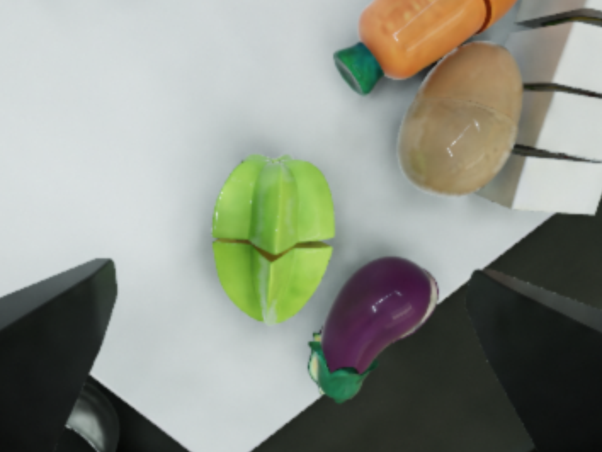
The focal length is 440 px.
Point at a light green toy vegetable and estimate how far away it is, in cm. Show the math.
Location: (278, 191)
Endpoints: (214, 204), (333, 204)
Size in pixels = 333 - 214 = 119 px
Physical size ≈ 4.6 cm
Depth = focal length × physical size / size in pixels = 440 × 4.6 / 119 = 17.0 cm
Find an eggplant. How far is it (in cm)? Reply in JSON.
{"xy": [371, 308], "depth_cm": 19.0}
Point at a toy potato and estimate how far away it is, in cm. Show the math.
Location: (451, 131)
Endpoints: (400, 130), (503, 165)
Size in pixels = √((503 - 400)² + (165 - 130)²) = 109 px
Physical size ≈ 3.9 cm
Depth = focal length × physical size / size in pixels = 440 × 3.9 / 109 = 15.7 cm
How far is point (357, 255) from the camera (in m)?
0.216
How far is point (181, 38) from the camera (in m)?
0.179
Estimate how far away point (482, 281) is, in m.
0.101
